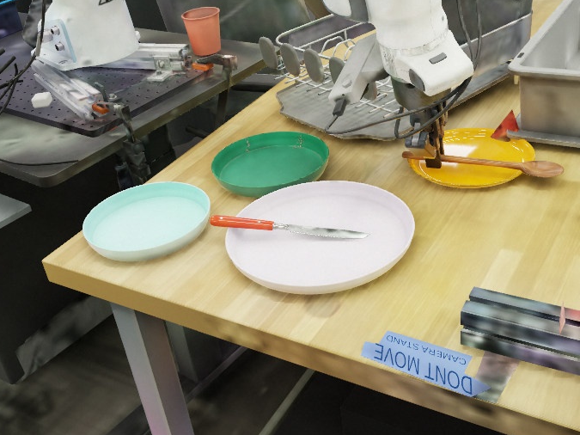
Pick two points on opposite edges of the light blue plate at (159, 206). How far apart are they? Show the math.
Physical span ≈ 18.4 cm
Edge pixels: (85, 237), (210, 206)
Apparent span = √((210 - 85)² + (237 - 206)²) = 129 px
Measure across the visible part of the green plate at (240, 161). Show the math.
Physical span ≈ 18.4 cm
Edge pixels: (215, 178), (327, 145)
Apparent span = √((327 - 215)² + (178 - 145)²) = 117 px
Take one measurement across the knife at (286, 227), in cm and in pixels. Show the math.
Physical span ≈ 21.0 cm
Edge pixels: (209, 220), (368, 235)
Apparent span = √((368 - 209)² + (235 - 220)²) = 160 px
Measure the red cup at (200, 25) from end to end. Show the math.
Physical span ≈ 10.4 cm
Edge pixels: (200, 7), (201, 55)
Apparent span = √((201 - 200)² + (55 - 7)²) = 48 px
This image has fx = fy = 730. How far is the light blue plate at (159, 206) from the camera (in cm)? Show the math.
Distance from the camera = focal length × physical span / apparent span = 730 × 18.4 / 129 = 104.1 cm
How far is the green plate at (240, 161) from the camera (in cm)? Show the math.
Distance from the camera = focal length × physical span / apparent span = 730 × 18.4 / 117 = 114.8 cm
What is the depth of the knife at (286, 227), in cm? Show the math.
Distance from the camera = focal length × physical span / apparent span = 730 × 21.0 / 160 = 95.8 cm
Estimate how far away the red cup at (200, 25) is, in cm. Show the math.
Distance from the camera = focal length × physical span / apparent span = 730 × 10.4 / 48 = 158.2 cm
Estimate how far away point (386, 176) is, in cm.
107.4
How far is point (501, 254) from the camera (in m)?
0.88
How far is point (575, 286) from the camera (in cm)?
80.7
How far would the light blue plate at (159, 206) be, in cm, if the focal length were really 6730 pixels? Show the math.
Distance from the camera = focal length × physical span / apparent span = 6730 × 18.4 / 129 = 959.9 cm
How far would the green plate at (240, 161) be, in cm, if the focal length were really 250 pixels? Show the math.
Distance from the camera = focal length × physical span / apparent span = 250 × 18.4 / 117 = 39.3 cm
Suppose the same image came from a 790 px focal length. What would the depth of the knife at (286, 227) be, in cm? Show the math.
Distance from the camera = focal length × physical span / apparent span = 790 × 21.0 / 160 = 103.7 cm
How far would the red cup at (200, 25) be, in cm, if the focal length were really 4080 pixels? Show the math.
Distance from the camera = focal length × physical span / apparent span = 4080 × 10.4 / 48 = 884.0 cm
